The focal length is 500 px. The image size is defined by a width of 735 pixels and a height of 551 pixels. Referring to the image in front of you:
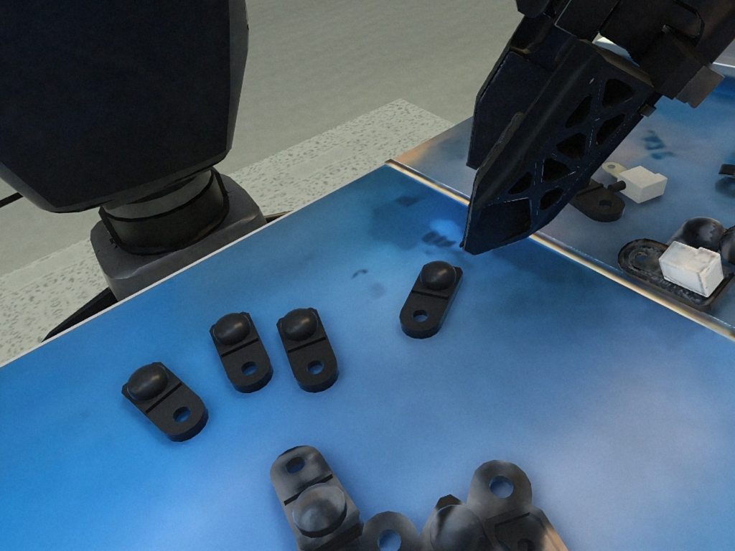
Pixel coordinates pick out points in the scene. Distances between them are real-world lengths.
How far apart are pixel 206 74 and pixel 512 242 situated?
21.6cm

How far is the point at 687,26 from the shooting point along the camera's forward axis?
136 millimetres

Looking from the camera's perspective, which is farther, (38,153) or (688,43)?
(38,153)

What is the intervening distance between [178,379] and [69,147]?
157 millimetres

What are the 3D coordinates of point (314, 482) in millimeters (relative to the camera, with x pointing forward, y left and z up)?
(162, 17, -67)

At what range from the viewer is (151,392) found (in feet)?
0.677

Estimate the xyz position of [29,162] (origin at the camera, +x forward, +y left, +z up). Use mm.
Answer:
(276, 185, 62)

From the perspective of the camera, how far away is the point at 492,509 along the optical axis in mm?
153

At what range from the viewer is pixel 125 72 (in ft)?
0.872

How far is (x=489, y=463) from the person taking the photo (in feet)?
0.538

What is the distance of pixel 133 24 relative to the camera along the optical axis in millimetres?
252

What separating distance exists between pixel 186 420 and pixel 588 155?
171mm

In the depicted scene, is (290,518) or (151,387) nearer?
(290,518)

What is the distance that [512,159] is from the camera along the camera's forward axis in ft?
0.506

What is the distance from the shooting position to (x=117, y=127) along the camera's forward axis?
0.285m

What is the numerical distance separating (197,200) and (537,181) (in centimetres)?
28.9

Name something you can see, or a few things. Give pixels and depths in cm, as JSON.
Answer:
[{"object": "black bracket", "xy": [433, 291], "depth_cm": 22.8}]
